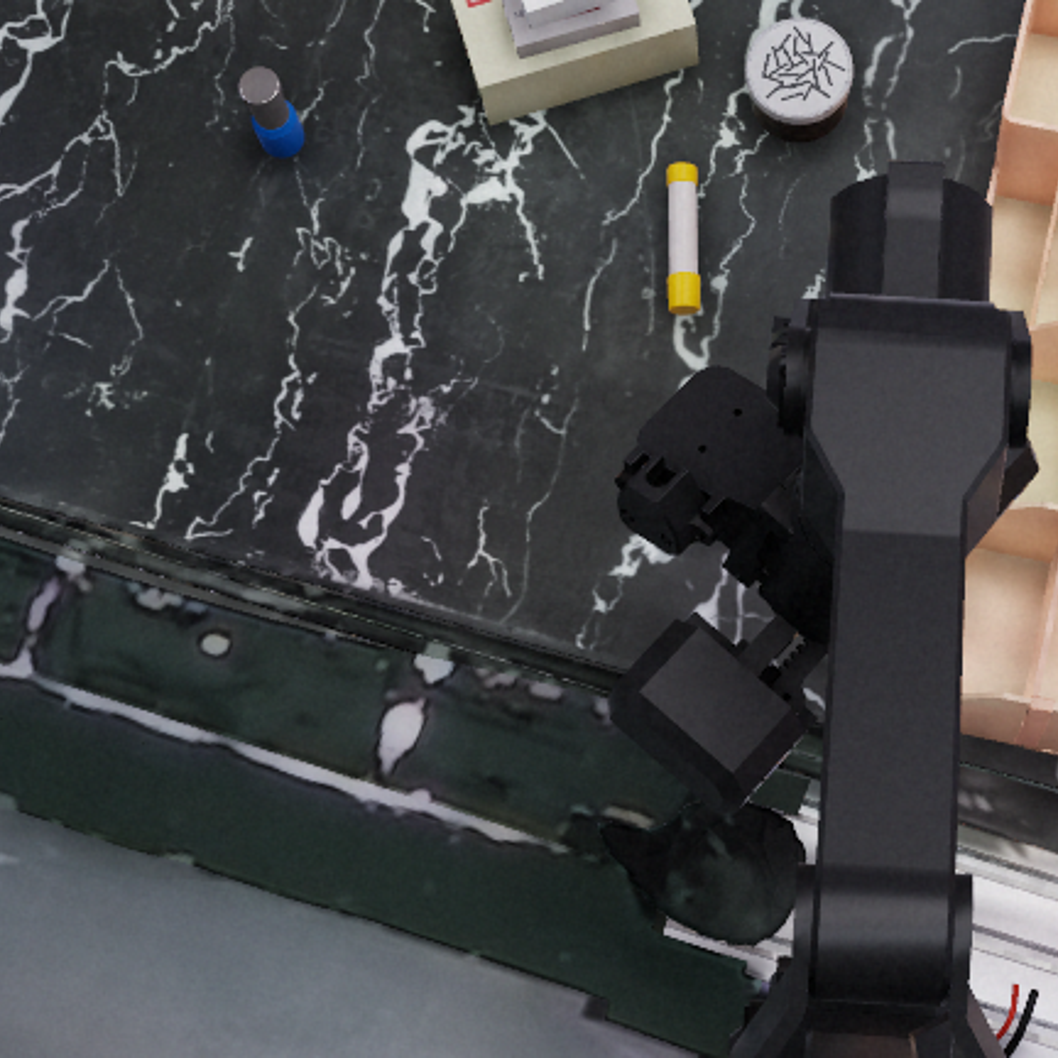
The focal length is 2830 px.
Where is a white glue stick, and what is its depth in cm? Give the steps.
Pixel: (686, 233)
Edges: (681, 162), (684, 315)
Span in pixels = √((684 − 681)² + (315 − 162)²) = 153 px
True span ≈ 7.1 cm
Depth = focal length × true span ÷ span in pixels = 2830 × 7.1 ÷ 153 = 131.3 cm
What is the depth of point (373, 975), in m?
1.195
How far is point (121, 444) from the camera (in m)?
1.250
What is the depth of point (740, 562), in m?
1.005
